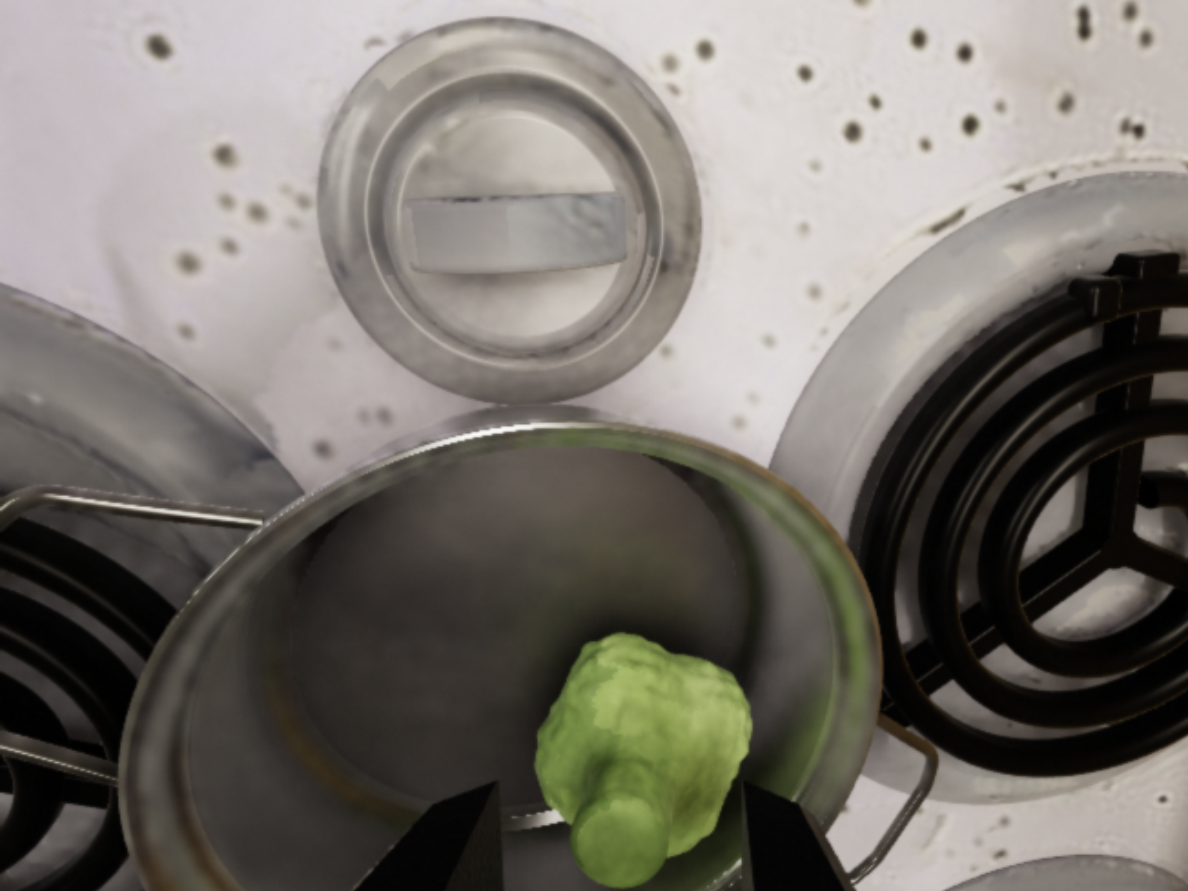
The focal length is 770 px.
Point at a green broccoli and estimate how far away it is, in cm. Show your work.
Position in the image: (687, 731)
Edges: (584, 874), (681, 654)
Span in pixels = √((681 − 584)² + (874 − 654)²) = 240 px
True span ≈ 3.6 cm
Distance from the camera = focal length × true span / span in pixels = 770 × 3.6 / 240 = 11.6 cm
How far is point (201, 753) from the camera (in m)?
0.100
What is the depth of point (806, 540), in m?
0.110
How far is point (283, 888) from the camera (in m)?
0.111
